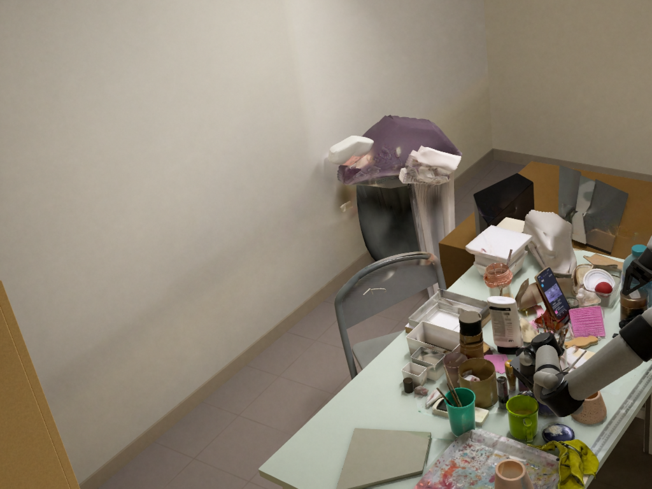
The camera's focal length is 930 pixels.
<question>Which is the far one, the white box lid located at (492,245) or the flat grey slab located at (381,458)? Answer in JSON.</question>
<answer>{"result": "white box lid"}</answer>
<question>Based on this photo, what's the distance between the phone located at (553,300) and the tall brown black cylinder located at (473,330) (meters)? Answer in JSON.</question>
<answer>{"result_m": 0.35}</answer>
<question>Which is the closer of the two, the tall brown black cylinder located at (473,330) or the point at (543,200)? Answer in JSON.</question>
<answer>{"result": "tall brown black cylinder located at (473,330)"}</answer>
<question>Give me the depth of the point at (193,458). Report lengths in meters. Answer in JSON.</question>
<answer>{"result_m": 3.88}</answer>
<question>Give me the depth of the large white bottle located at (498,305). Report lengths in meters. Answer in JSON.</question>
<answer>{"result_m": 2.82}</answer>
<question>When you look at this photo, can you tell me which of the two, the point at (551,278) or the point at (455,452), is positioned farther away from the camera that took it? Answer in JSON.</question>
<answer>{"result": "point at (551,278)"}</answer>
